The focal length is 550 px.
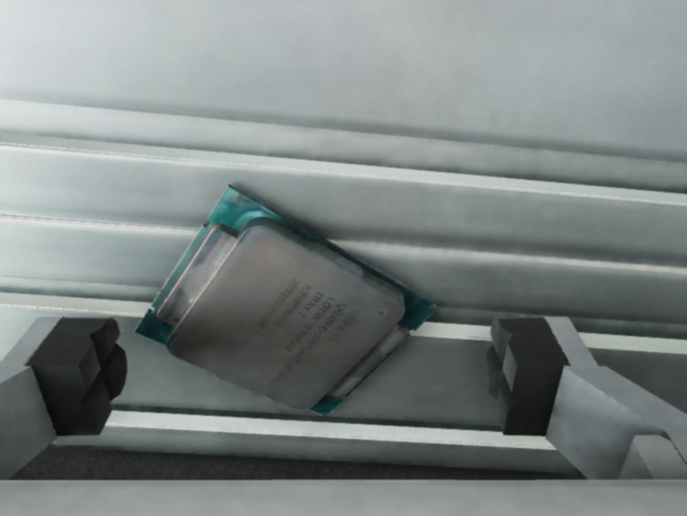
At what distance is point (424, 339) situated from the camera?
0.130m

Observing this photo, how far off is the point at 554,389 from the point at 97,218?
0.094m

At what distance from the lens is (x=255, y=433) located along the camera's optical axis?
150 mm

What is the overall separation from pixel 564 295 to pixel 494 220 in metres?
0.027

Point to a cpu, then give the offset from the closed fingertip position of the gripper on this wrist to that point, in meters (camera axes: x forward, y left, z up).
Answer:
[218,311], offset (-0.001, 0.018, 0.006)

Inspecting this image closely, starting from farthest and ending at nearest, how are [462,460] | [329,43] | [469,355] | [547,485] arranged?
[462,460] > [469,355] > [329,43] > [547,485]

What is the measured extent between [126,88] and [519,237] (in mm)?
80

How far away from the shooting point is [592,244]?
0.377ft

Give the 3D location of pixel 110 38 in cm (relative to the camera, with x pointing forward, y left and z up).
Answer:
(9.0, 3.8, 3.6)

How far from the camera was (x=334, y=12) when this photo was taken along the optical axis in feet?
0.289

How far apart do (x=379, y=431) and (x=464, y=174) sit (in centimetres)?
7.9

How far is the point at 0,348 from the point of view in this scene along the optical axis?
0.130 m

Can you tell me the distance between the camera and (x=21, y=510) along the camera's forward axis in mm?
63

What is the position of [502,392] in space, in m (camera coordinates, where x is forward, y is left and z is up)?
(0.107, -0.031, -0.026)

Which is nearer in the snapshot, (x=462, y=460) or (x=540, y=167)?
(x=540, y=167)

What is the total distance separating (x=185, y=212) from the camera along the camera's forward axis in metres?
0.109

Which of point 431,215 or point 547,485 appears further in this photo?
point 431,215

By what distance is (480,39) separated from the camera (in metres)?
0.091
